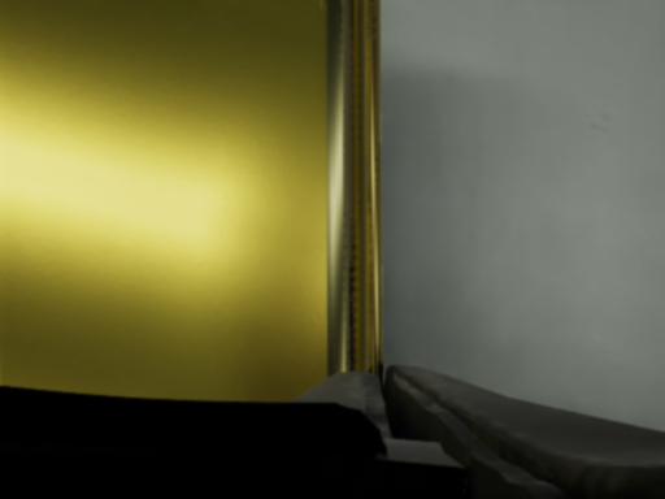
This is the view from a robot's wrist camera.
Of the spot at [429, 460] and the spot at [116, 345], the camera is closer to the spot at [429, 460].
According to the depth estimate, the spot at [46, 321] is 11 cm from the camera.
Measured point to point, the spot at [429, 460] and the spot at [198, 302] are 10 cm apart.
